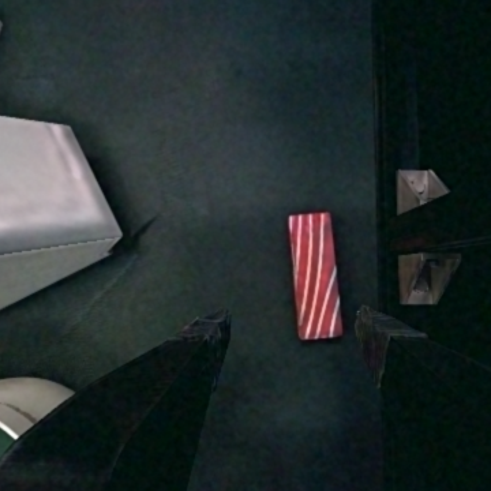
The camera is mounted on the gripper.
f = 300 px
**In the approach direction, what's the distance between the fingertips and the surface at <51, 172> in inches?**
Around 2 in forward.

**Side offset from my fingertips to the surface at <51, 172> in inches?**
5 in left to line up with the surface at <51, 172>.

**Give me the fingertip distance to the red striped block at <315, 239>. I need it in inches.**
Something like 3 in.

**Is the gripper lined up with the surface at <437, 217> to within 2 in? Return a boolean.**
False

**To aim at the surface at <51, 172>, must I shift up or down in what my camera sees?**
I'd say up.

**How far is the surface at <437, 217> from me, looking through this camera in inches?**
I'd say 5 in.

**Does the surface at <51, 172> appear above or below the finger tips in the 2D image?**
The surface at <51, 172> appears above the finger tips in the 2D image.

